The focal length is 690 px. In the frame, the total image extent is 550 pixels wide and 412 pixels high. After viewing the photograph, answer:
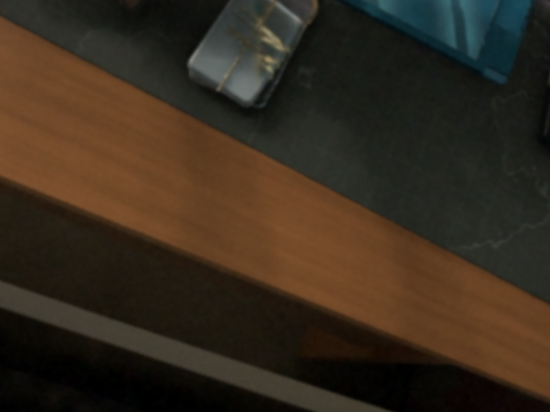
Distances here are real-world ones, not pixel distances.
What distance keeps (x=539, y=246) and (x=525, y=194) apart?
44mm

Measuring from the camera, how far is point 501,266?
1.809 feet

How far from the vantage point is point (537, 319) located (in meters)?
0.550

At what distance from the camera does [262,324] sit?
1301 mm

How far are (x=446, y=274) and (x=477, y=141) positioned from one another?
0.117 meters

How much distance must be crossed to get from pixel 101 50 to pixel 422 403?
60.1cm

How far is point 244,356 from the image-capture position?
1.284m

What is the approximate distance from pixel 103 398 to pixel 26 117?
2.410ft

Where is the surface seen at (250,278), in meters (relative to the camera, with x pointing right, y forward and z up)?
(-0.017, 0.519, -0.053)

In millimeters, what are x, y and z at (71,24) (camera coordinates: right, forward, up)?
(-155, 529, 139)

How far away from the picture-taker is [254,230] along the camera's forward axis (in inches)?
20.64

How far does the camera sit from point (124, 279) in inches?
50.17

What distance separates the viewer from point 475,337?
538 mm

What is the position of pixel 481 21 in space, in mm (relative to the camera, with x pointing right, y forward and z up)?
(184, 594, 164)

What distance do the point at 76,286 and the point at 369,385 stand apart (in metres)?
0.566

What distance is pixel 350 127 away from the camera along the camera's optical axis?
0.553 m

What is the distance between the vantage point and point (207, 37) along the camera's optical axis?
0.526 meters

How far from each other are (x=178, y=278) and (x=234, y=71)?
2.673ft

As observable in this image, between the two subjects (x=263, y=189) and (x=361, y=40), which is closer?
(x=263, y=189)
